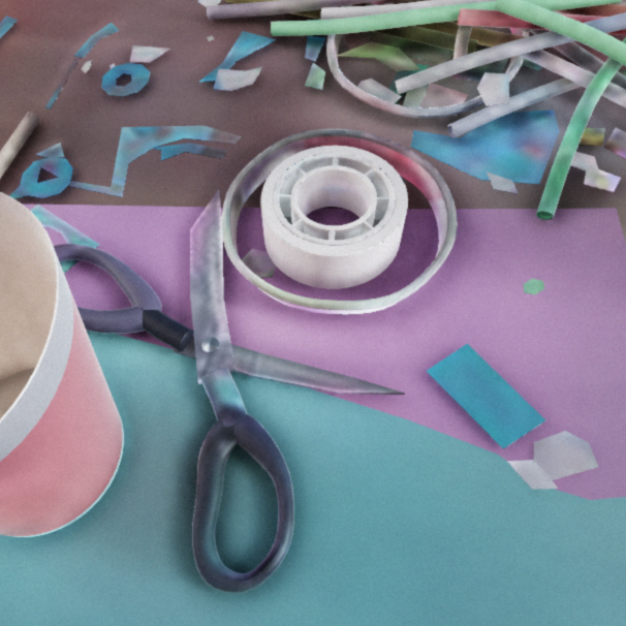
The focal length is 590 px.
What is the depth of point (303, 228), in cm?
20.8
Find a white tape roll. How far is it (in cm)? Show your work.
Pixel: (347, 264)
Endpoints: (262, 217), (405, 217)
Apparent span = 405 - 262 = 143 px
Real span ≈ 5.0 cm
Depth = focal length · real span / apparent span = 590 · 5.0 / 143 = 20.6 cm
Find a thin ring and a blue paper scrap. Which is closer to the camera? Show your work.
Thin ring: at (272, 159), depth ≈ 23.9 cm
Blue paper scrap: at (469, 388), depth ≈ 19.0 cm
Comparison: 19.0 < 23.9
Answer: blue paper scrap
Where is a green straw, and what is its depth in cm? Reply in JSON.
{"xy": [596, 35], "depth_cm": 23.0}
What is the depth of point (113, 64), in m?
0.286
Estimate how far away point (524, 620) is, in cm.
15.9
